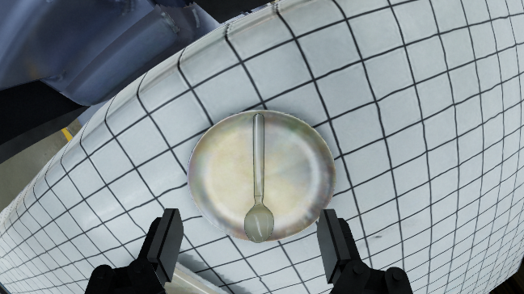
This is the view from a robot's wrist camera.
[request] Identify whether pixel (184, 283) is left or right of the gripper in the image.
[reply] Left
[request] How far is pixel (180, 275) laterally from where the fingertips are? No need to be exact. Write numbers in words.
[reply] Left: nine centimetres
[request] How far left/right must the TCP travel to sit in line with pixel (33, 62)? No need to be exact. Write numbers in words.
[reply] Left: twenty-nine centimetres
[request] Tell me if the tool tip is pointed at the clear spoon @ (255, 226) with no more than 5 centimetres of miss.
[reply] No
